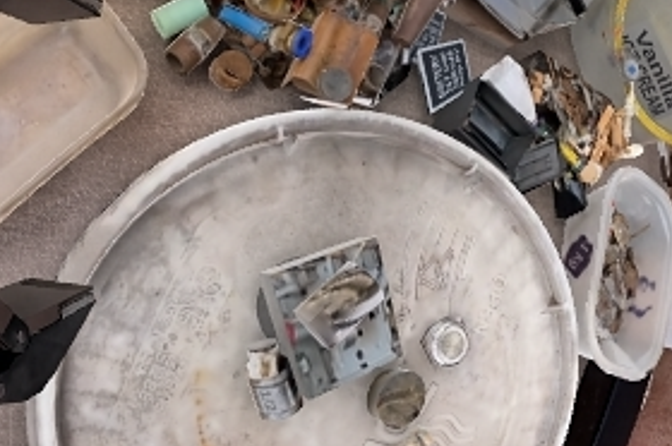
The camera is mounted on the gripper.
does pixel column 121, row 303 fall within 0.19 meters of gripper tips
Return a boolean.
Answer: true
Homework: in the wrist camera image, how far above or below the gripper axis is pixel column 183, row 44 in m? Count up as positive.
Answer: 0.072
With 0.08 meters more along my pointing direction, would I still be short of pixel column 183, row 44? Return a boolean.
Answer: true
